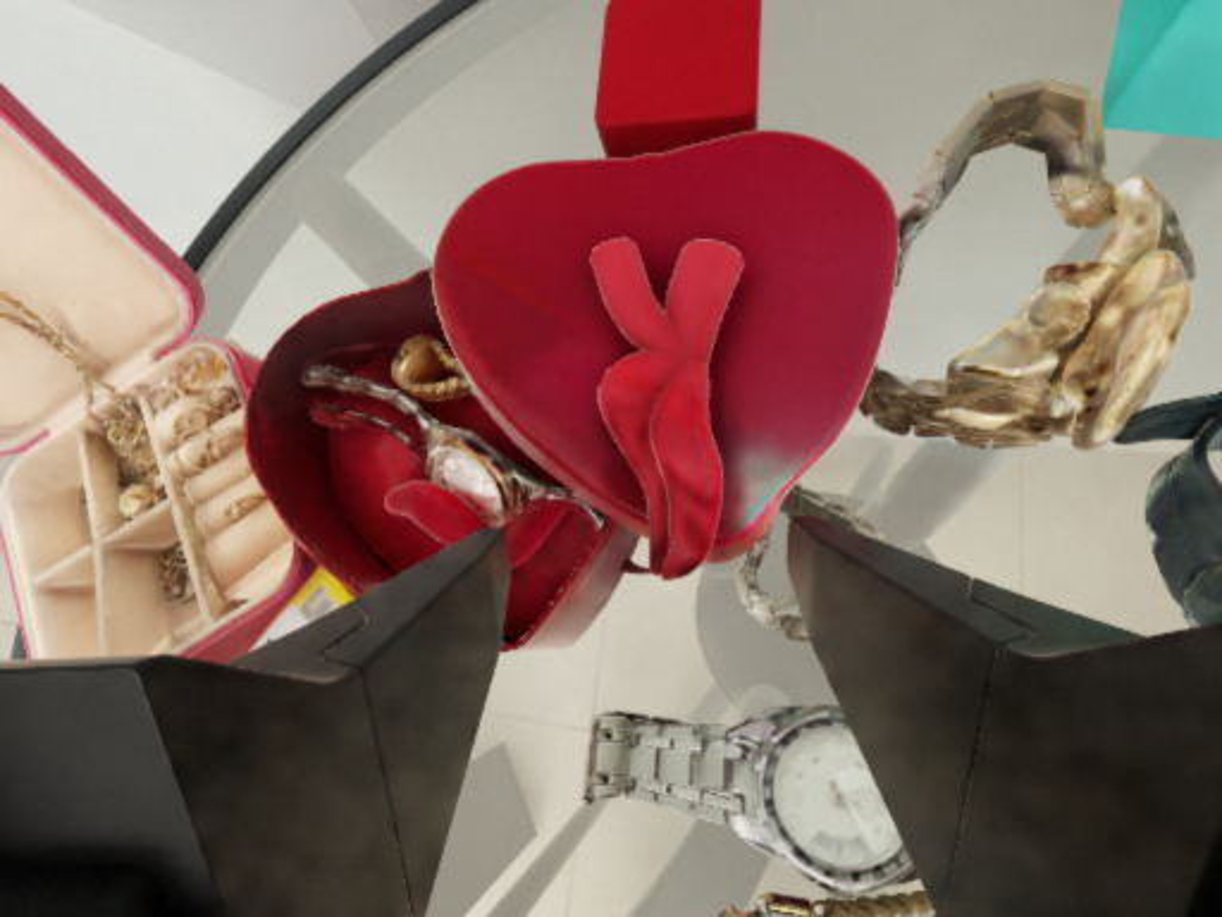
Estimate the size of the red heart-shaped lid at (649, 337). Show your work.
Physical size ≈ 12.9 cm
Edge pixels: (520, 448), (857, 160)
Apparent size = √((857 - 520)² + (448 - 160)²) = 443 px
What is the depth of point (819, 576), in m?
0.092
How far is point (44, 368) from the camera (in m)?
0.235
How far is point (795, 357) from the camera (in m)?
0.160
